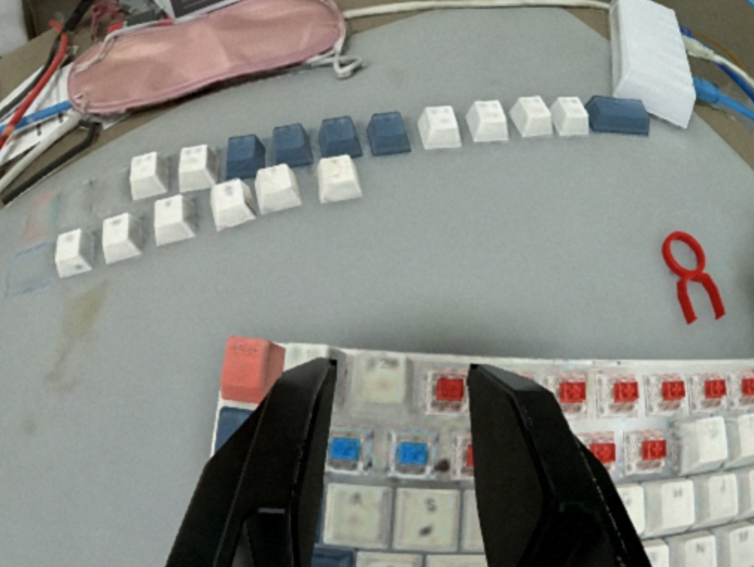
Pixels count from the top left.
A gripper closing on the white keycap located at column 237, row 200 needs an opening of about two centimetres.
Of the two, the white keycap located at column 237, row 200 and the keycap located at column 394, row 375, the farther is the white keycap.
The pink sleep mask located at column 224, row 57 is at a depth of twenty-three centimetres.
